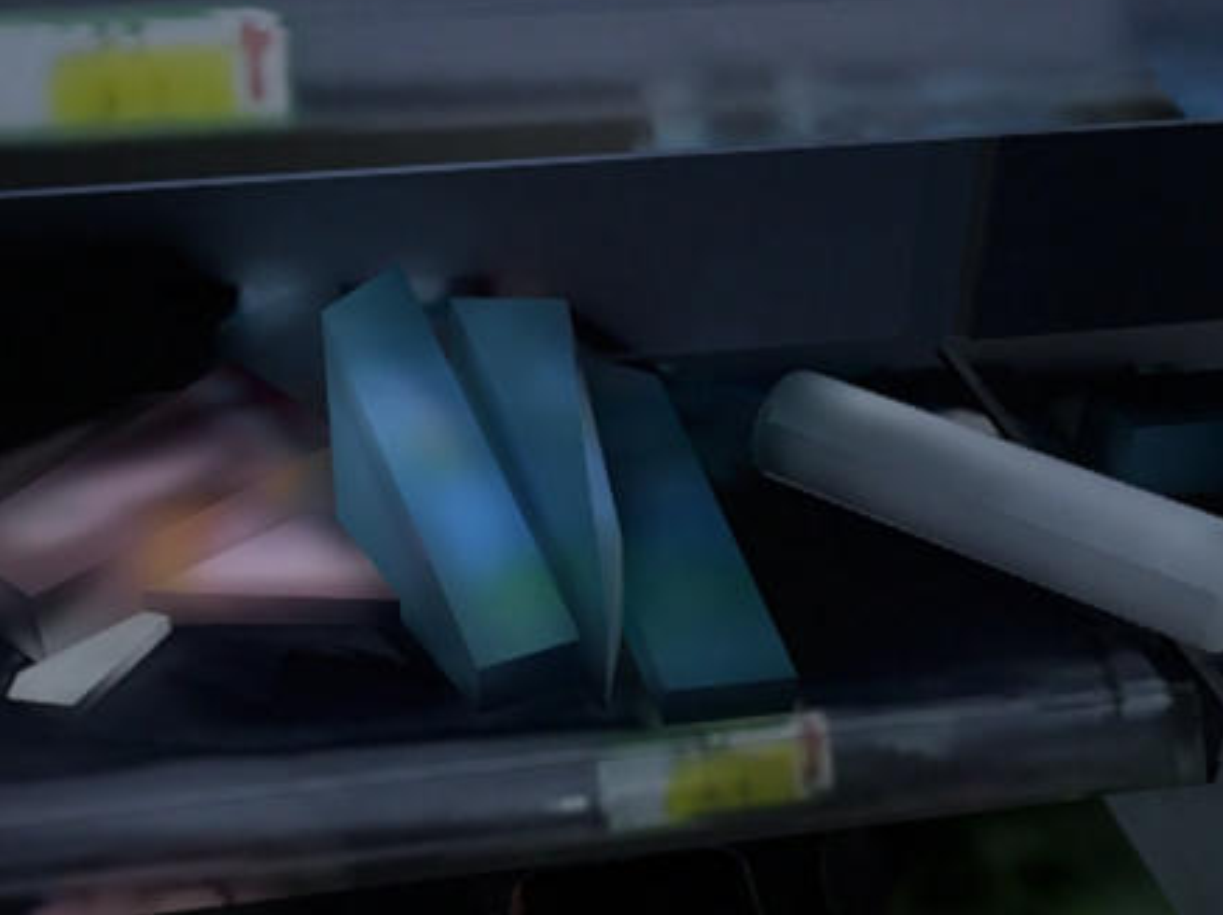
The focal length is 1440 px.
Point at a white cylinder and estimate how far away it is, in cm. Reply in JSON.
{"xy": [950, 471], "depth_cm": 62.3}
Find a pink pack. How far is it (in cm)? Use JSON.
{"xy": [155, 510], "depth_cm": 60.7}
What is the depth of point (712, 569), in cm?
59.2
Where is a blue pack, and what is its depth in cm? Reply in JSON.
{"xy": [387, 418], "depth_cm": 58.1}
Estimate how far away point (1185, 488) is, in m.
0.686
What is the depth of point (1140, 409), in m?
0.676
